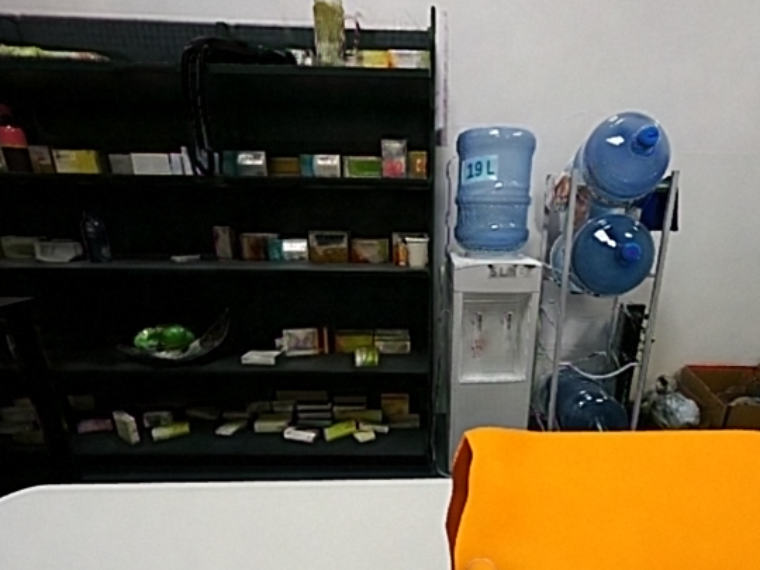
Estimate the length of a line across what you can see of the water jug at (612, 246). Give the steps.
Physical size: about 27.4 cm
Edge pixels: (612, 214), (612, 295)
Size in pixels = 295 - 214 = 81 px
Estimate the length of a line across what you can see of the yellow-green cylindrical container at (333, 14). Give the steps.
Physical size: about 11.3 cm
Edge pixels: (314, 17), (351, 13)
Size in pixels = sqrt((351 - 314)^2 + (17 - 13)^2) = 37 px
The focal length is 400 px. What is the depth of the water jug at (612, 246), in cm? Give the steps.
Distance from the camera = focal length * physical size / size in pixels = 400 * 27.4 / 81 = 135.3 cm
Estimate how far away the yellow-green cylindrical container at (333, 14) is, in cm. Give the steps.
Distance from the camera = focal length * physical size / size in pixels = 400 * 11.3 / 37 = 122.2 cm
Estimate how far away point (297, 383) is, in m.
1.92
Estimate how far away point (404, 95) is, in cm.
139.5
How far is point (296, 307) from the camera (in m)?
1.80
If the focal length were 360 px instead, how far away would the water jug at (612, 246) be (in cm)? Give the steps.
Distance from the camera = focal length * physical size / size in pixels = 360 * 27.4 / 81 = 121.8 cm
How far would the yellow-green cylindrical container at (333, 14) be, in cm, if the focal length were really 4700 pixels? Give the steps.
Distance from the camera = focal length * physical size / size in pixels = 4700 * 11.3 / 37 = 1435.4 cm
